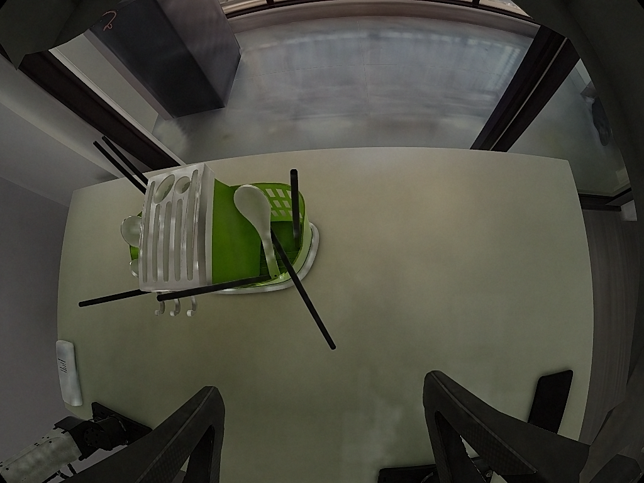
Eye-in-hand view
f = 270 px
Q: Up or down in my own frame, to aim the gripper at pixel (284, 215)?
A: down
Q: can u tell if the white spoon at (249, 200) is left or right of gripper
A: left
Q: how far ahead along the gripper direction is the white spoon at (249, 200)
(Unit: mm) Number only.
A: 255
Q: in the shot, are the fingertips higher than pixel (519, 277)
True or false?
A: False
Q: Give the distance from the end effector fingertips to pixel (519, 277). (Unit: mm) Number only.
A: 412
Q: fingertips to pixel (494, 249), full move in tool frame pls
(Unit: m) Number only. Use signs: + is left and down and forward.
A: -0.284, 0.057, 0.266
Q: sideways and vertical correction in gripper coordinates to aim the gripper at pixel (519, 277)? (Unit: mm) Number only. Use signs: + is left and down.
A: -327, 94
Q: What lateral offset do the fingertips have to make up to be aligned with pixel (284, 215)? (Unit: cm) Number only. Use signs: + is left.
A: 4.2
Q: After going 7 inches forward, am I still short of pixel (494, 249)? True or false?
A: True
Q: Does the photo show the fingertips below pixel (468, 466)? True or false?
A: False
